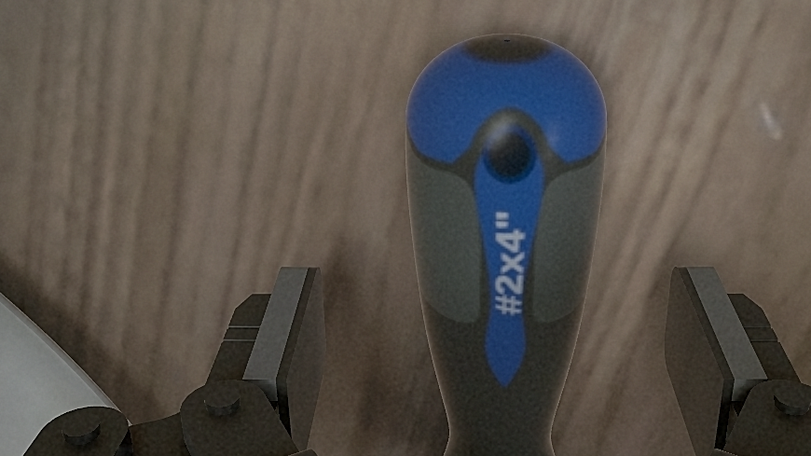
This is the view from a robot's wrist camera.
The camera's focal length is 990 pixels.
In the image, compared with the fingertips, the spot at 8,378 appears lower.
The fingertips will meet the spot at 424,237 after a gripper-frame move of 1.3 cm left, 1.2 cm up and 0.6 cm forward.
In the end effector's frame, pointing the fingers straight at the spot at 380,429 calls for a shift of 2.6 cm left and 5.5 cm down.
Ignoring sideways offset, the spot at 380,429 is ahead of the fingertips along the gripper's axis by 3.4 cm.
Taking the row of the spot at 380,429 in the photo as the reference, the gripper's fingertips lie above it.
